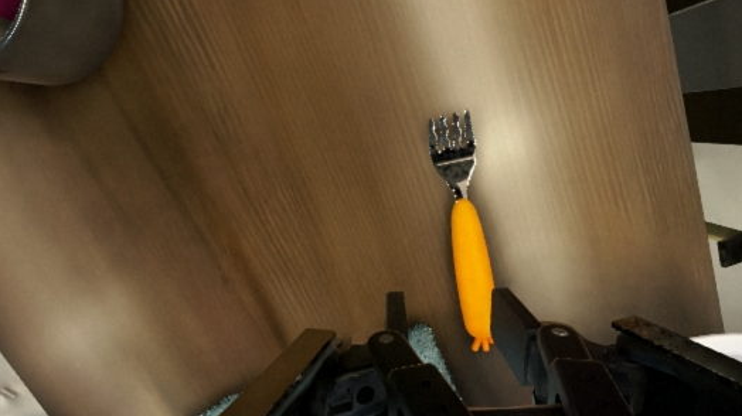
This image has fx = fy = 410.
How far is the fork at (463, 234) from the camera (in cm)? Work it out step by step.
True span ≈ 12.6 cm
Opposite edges: (452, 150), (478, 349)
Span in the image = √((478 − 452)² + (349 − 150)²) = 201 px
Distance = focal length × true span ÷ span in the image = 410 × 12.6 ÷ 201 = 25.7 cm
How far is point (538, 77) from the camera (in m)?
0.23
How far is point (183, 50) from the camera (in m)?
0.22
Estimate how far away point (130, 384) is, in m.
0.27
